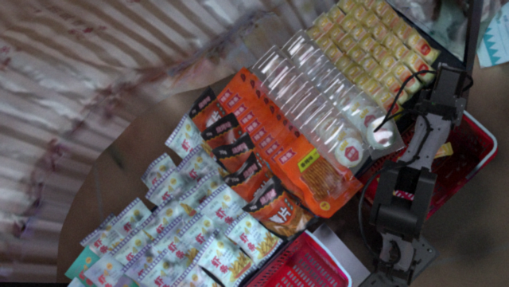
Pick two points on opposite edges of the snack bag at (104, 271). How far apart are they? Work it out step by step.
True size: about 8.0 cm
Edge pixels: (96, 262), (116, 284)
Size in the image = sqrt((116 - 96)^2 + (284 - 262)^2) = 30 px
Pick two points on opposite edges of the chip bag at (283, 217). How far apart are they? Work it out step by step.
True size: about 15.4 cm
Edge pixels: (258, 192), (300, 234)
Size in the image = sqrt((300 - 258)^2 + (234 - 192)^2) = 59 px
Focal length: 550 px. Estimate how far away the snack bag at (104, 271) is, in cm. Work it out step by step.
Depth = focal length * true size / size in the image = 550 * 8.0 / 30 = 146.7 cm
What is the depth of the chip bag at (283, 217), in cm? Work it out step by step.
Depth = focal length * true size / size in the image = 550 * 15.4 / 59 = 143.6 cm
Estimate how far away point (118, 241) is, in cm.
153.9
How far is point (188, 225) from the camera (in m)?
1.429
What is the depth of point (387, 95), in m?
1.382
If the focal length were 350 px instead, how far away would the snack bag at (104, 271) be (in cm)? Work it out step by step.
Depth = focal length * true size / size in the image = 350 * 8.0 / 30 = 93.3 cm
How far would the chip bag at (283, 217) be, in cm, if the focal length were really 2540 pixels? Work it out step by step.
Depth = focal length * true size / size in the image = 2540 * 15.4 / 59 = 663.0 cm
